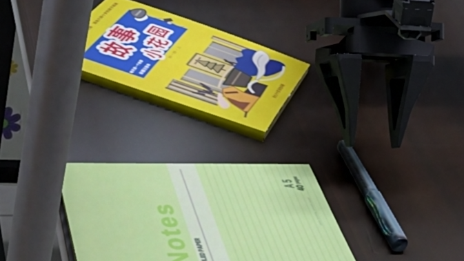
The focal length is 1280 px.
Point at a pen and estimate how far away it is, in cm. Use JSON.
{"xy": [365, 187], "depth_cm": 106.3}
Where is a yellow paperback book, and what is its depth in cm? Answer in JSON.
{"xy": [138, 47], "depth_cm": 116.0}
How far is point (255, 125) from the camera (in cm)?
110.1
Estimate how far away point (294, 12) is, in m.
1.323
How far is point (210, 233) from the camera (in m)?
0.967
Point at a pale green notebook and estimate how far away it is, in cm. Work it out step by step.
Location: (148, 223)
Opposite edges: (69, 229), (336, 222)
Apparent span = sqrt((336 - 69)^2 + (229 - 222)^2) = 267 px
Actual span: about 21.2 cm
Depth = focal length * actual span / apparent span = 1280 * 21.2 / 267 = 101.6 cm
